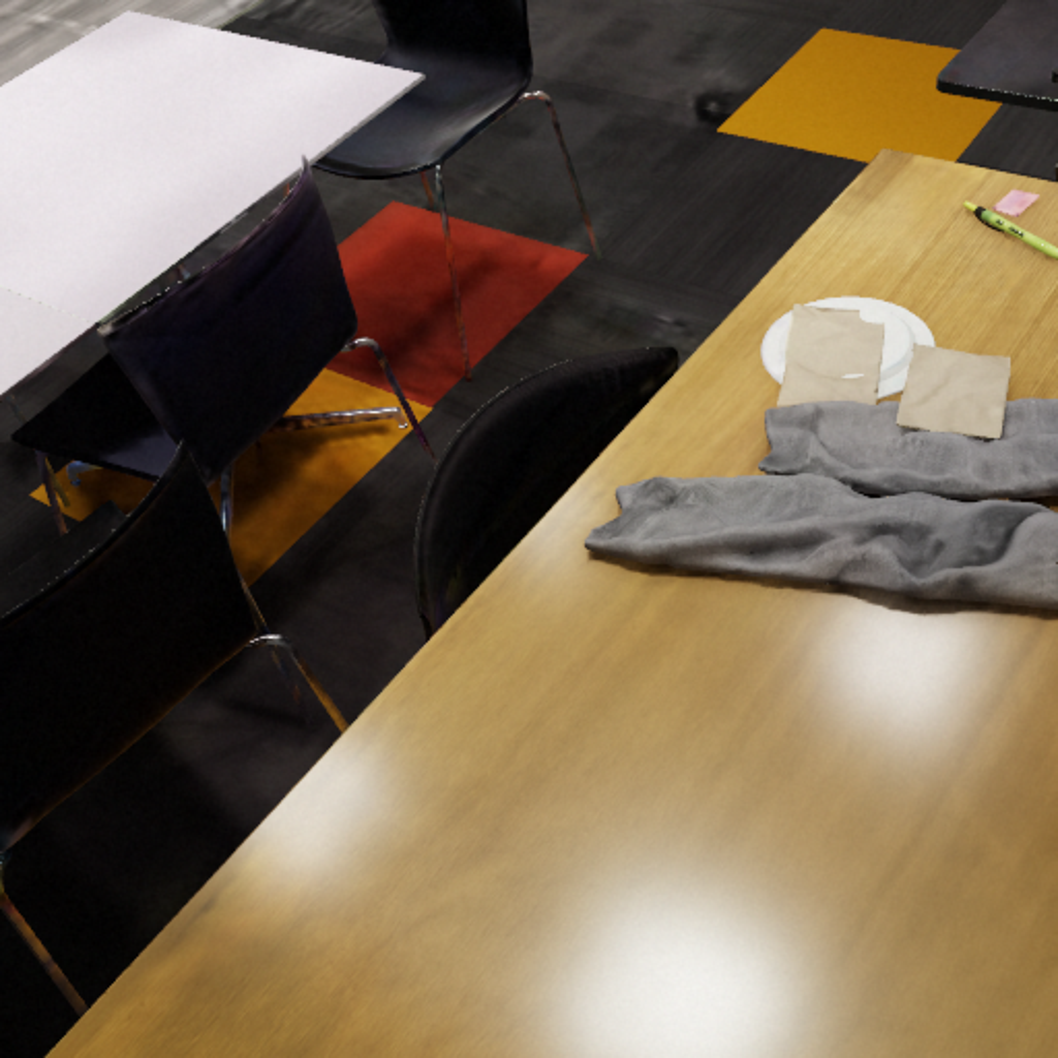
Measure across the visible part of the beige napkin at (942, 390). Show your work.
True size ≈ 10.3 cm
Edge pixels: (905, 385), (1005, 400)
Size in pixels = √((1005 − 905)² + (400 − 385)²) = 101 px
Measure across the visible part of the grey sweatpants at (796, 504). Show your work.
True size ≈ 39.6 cm
Edge pixels: (619, 504), (1040, 504)
Size in pixels = 1040 − 619 = 421 px
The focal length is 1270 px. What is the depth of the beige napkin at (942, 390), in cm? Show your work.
Distance from the camera = focal length × true size ÷ size in pixels = 1270 × 10.3 ÷ 101 = 129.5 cm
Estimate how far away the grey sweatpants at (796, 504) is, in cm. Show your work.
Distance from the camera = focal length × true size ÷ size in pixels = 1270 × 39.6 ÷ 421 = 119.5 cm
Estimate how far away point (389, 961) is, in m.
1.00
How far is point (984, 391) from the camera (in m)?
1.34
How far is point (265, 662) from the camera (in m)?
2.27
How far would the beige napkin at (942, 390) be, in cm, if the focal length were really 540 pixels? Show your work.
Distance from the camera = focal length × true size ÷ size in pixels = 540 × 10.3 ÷ 101 = 55.1 cm
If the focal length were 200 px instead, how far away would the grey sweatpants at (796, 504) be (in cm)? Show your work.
Distance from the camera = focal length × true size ÷ size in pixels = 200 × 39.6 ÷ 421 = 18.8 cm
